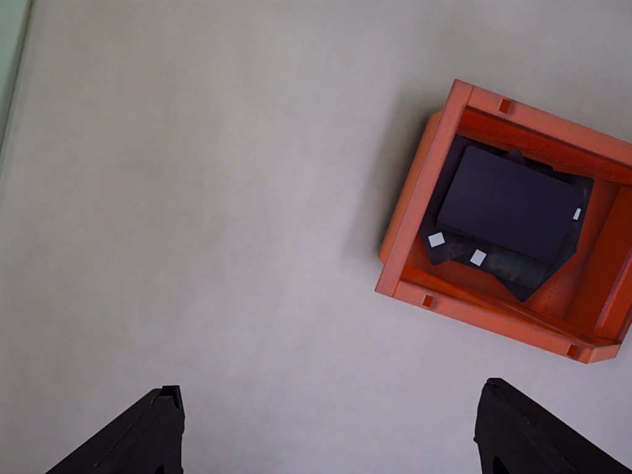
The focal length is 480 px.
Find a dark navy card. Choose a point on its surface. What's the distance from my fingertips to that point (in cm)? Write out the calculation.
Where the fingertips would meet: pixel (326, 408), depth: about 9.5 cm
Dark navy card: pixel (476, 194), depth: about 32.2 cm
Ahead = object depth - fingertip depth = 32.2 - 9.5 = 22.7 cm
Right of the fingertips: about 10.5 cm
Down from the fingertips: about -6.2 cm
Straight-line distance = sqrt(ahead^2 + right^2 + down^2) = sqrt(22.7^2 + 10.5^2 + (-6.2)^2) = 25.8 cm
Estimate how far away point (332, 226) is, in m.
0.34
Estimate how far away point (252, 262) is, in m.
0.35
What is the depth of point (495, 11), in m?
0.32
